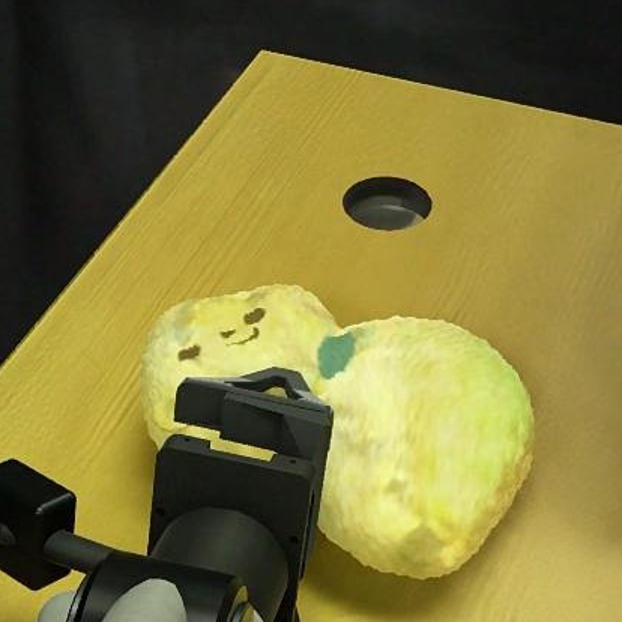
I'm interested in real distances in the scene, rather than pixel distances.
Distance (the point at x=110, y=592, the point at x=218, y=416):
139mm
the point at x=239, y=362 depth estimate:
694mm
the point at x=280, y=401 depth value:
609mm
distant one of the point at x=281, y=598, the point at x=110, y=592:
the point at x=281, y=598
